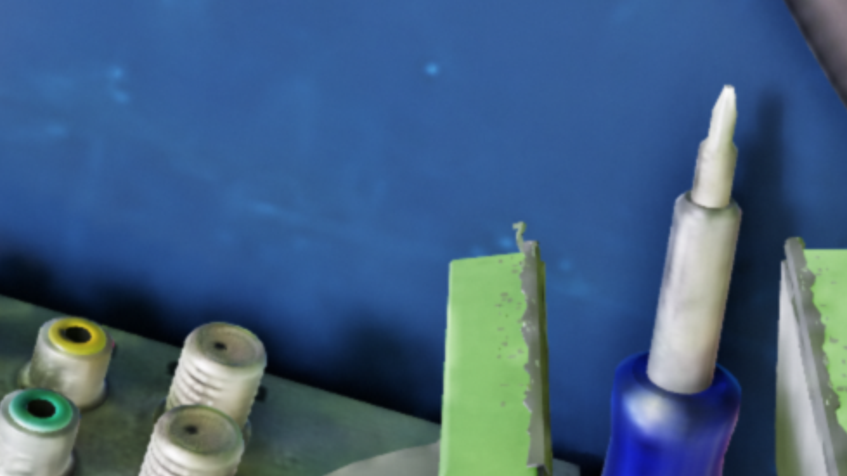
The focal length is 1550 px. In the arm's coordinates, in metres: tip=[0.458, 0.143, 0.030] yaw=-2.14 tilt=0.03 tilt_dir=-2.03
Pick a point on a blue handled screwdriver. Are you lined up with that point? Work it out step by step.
Blue handled screwdriver: pixel (679, 438)
Going straight down, the gripper lands at: (638, 127)
Offset right in the image: about 0.004 m
Offset up in the image: about -0.033 m
Image right, in the arm's axes = (cos(yaw), sin(yaw)) = (cos(-2.14), sin(-2.14)) = (-0.539, -0.842)
Image up, in the arm's axes = (-sin(yaw), cos(yaw)) = (0.842, -0.539)
Move = offset right * image right + offset up * image up = 0.004 * (-0.539, -0.842) + (-0.033) * (0.842, -0.539) = (-0.030, 0.014) m
Goal = tip + move = (0.458, 0.143) + (-0.030, 0.014) = (0.428, 0.157) m
Distance to move = sqrt((-0.030)^2 + 0.014^2) = 0.033 m
Lined up (within 0.02 m)? 0.033 >= 0.02, so no
